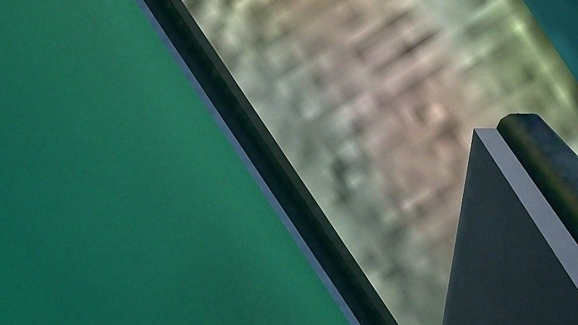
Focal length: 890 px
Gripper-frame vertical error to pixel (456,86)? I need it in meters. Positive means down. 0.014
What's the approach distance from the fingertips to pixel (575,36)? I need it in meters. 0.082
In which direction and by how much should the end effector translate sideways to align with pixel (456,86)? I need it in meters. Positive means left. -0.046
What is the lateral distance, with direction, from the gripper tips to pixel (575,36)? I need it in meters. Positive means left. -0.068
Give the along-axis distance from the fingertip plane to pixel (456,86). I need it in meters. 0.077
